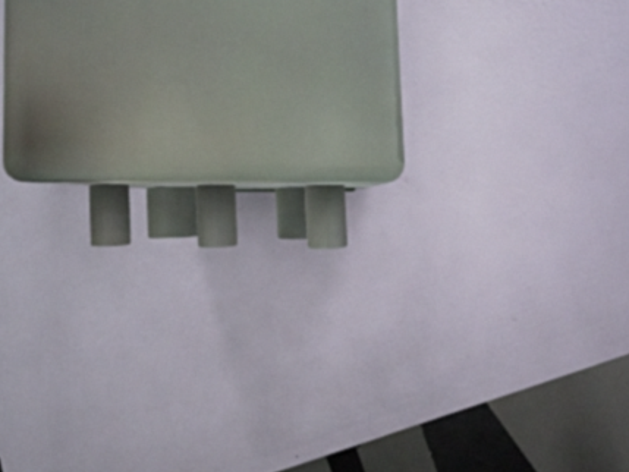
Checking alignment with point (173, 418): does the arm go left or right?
Hmm, left.
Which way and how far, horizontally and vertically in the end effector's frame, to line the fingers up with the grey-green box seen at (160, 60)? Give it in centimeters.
You'd move 3.3 centimeters to the left and 4.4 centimeters up.
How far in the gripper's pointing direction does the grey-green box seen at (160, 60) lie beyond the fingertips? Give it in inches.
Close to 2.5 inches.
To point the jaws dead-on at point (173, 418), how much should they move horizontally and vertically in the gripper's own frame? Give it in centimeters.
In the gripper frame, pointing the fingers straight at point (173, 418) calls for a shift of 6.0 centimeters to the left and 12.9 centimeters down.
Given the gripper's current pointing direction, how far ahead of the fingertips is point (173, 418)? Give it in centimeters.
Point (173, 418) is 15.8 centimeters ahead.
